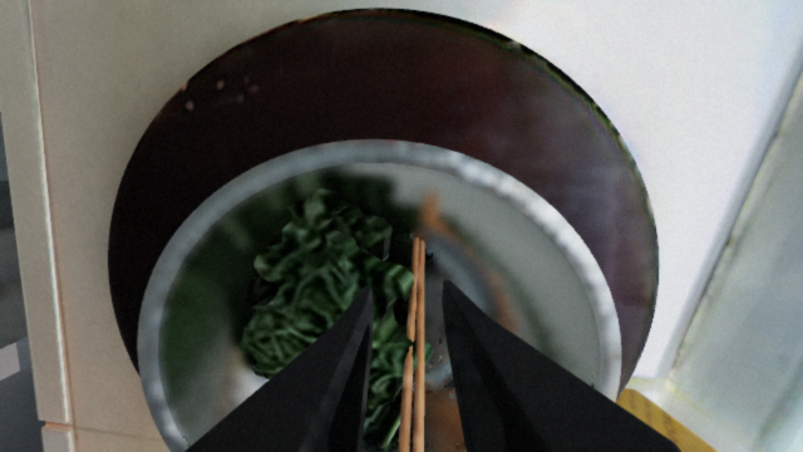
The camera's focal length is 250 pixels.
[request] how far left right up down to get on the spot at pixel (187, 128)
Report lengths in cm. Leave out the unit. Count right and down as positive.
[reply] -13.0, -5.8
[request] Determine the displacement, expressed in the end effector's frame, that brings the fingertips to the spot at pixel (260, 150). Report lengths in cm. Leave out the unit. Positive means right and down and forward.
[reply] -8.8, -4.6, 7.6
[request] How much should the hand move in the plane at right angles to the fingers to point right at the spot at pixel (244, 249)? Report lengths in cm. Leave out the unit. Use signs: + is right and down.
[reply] -8.5, -0.5
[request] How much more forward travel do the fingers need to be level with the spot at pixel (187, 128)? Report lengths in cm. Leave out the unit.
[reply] 8.0
